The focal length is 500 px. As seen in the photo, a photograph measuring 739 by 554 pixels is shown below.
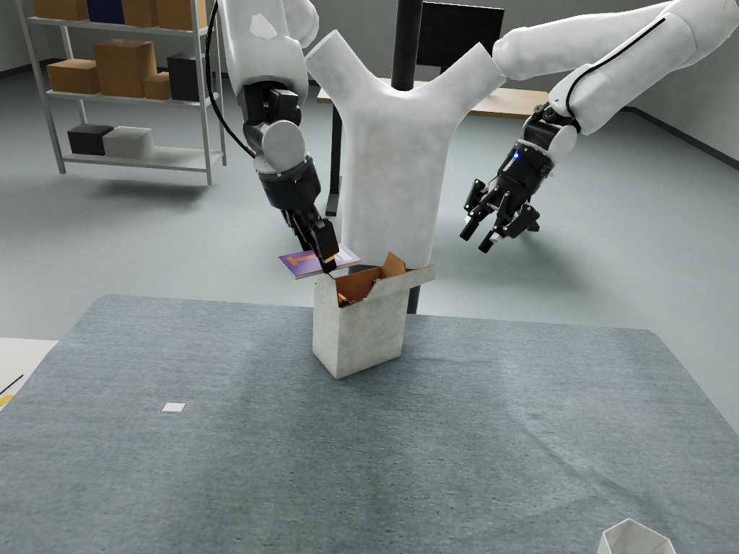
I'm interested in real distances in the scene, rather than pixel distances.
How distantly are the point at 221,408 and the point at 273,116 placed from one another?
17.51 inches

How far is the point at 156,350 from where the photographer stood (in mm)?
872

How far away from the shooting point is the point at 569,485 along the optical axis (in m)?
0.701

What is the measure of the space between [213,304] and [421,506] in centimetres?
56.8

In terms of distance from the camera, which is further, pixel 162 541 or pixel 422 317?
pixel 422 317

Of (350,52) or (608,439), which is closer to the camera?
(608,439)

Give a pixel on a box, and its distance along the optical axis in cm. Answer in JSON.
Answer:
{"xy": [351, 346], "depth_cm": 82.4}

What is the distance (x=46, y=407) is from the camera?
0.748 meters

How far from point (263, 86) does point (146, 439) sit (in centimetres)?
51.2

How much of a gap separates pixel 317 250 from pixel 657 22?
0.608 meters

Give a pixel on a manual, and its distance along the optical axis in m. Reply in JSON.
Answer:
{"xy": [298, 267], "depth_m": 0.740}

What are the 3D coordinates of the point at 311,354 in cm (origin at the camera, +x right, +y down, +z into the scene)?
(-10.4, 13.9, 89.6)

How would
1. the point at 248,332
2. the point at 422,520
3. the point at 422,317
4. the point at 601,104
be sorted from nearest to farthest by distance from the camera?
the point at 422,520 → the point at 601,104 → the point at 248,332 → the point at 422,317

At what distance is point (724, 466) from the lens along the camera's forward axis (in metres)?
0.752

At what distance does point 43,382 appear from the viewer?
2.590 feet

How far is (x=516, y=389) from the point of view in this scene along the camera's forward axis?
85.9 centimetres

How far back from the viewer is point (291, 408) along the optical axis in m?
0.783

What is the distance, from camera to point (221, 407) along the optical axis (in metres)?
0.775

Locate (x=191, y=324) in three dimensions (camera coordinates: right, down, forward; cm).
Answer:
(-33.5, 9.0, 94.1)
